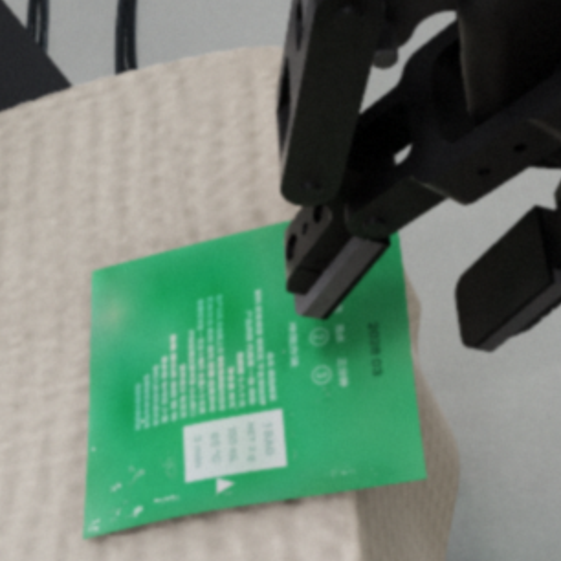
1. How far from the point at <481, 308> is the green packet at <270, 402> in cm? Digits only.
6.0
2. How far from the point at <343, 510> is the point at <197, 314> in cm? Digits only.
7.4
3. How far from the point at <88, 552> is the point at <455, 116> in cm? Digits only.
15.4
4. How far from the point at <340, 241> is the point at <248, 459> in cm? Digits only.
7.0
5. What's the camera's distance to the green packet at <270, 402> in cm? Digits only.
30.5
